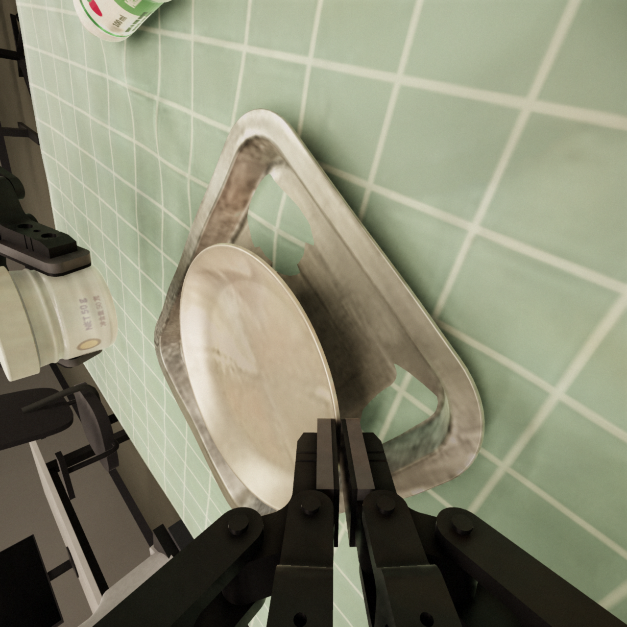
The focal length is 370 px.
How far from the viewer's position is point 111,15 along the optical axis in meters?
0.216

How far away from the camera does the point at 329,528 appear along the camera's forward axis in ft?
0.301

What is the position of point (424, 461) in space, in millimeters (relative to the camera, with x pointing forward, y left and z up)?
(149, -45, -59)

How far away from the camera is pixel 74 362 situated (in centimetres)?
19.9

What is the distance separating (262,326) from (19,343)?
0.103m

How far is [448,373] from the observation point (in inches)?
5.12

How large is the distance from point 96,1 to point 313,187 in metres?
0.187

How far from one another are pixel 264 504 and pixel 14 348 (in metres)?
0.195

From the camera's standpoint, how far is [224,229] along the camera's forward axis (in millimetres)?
223

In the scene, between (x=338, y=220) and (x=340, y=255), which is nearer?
(x=338, y=220)

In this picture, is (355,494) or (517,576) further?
(355,494)

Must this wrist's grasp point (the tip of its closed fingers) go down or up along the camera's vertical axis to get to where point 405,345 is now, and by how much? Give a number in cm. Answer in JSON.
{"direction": "up", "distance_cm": 3.7}

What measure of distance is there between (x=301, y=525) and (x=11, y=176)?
213 mm

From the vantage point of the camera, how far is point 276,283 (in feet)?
0.529

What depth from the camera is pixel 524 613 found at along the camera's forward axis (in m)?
0.076

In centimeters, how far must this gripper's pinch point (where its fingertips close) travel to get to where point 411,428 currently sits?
4.5

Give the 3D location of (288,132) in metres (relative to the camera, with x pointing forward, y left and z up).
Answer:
(0.153, 0.010, 0.075)

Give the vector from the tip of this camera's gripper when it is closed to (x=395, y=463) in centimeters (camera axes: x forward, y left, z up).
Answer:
(2.6, -2.7, -1.5)

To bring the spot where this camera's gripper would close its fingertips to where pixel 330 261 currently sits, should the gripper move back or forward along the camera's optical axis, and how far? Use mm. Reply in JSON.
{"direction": "forward", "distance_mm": 39}

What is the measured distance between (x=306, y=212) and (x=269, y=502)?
0.151 meters

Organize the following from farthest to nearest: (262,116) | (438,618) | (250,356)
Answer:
(250,356) > (262,116) > (438,618)

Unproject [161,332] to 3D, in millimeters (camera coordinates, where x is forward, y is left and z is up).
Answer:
(311, 127, -16)

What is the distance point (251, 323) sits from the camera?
19.1 cm

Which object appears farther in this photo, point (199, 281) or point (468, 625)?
point (199, 281)

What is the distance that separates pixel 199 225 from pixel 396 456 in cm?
16.8

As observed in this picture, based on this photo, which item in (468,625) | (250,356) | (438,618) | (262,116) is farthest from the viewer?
(250,356)

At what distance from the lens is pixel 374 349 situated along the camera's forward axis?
0.557 ft
